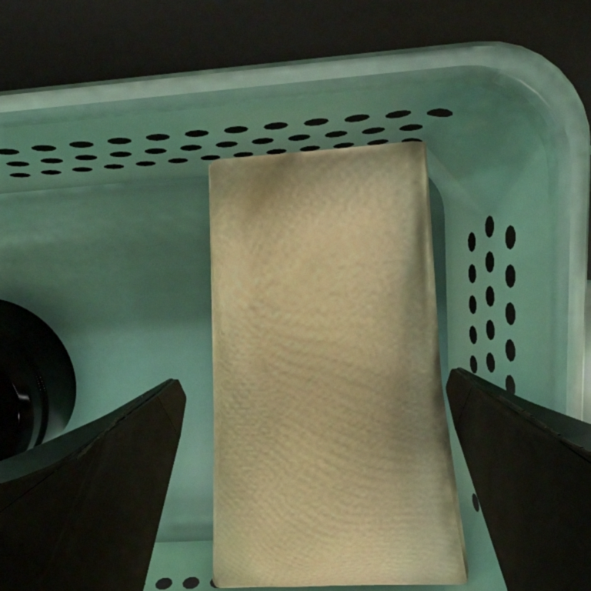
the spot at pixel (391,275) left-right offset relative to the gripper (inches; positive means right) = +0.8
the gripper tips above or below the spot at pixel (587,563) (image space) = above
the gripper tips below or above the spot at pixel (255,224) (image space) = below
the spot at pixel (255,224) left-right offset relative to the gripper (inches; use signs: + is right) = -0.6
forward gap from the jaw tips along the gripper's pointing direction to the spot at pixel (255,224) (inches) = 0.8
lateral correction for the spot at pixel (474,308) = right
